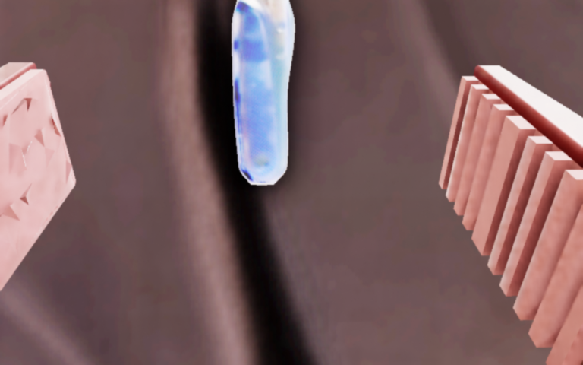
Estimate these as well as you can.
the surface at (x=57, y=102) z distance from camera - 19.7 cm
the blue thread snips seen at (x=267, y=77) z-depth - 18.9 cm
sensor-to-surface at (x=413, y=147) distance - 20.2 cm
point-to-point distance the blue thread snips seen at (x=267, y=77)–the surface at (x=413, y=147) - 7.1 cm
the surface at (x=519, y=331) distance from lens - 19.2 cm
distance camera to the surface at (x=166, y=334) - 18.5 cm
